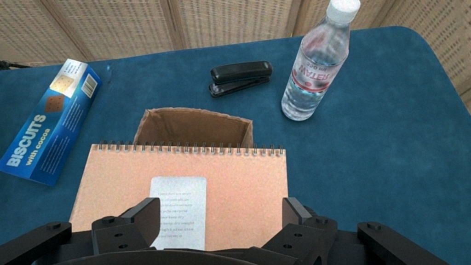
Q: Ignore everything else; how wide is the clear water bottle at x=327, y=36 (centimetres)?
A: I'd say 5.9 cm.
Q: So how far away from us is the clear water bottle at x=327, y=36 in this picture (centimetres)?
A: Somewhere near 29.1 cm.
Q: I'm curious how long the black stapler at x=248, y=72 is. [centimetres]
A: around 12.2 cm
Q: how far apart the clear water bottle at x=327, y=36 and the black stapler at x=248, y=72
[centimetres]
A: Close to 17.7 cm.
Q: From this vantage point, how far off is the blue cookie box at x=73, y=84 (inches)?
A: The blue cookie box at x=73, y=84 sits about 16.8 in away.
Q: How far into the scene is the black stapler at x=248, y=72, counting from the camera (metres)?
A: 0.447 m from the camera.
